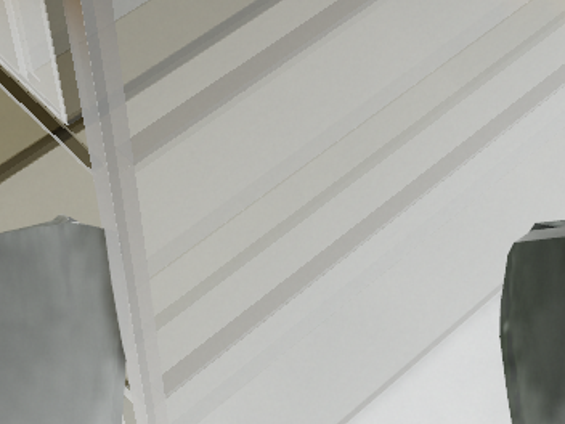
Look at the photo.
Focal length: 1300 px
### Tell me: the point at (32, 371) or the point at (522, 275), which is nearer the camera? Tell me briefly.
Closer: the point at (32, 371)

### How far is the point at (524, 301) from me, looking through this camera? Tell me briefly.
Maybe 0.100 m.

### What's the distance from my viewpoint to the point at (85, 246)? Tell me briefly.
0.084 m.

